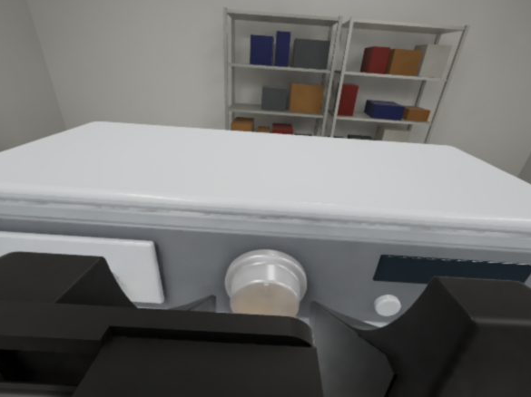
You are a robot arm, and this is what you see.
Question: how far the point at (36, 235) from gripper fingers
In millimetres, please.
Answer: Around 134 millimetres.

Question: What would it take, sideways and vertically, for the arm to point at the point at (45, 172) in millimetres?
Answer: Left 128 millimetres and up 74 millimetres.

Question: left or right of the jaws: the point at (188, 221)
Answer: Left.

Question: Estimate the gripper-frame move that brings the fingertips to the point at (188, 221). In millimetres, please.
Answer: Left 42 millimetres, up 51 millimetres and forward 11 millimetres.

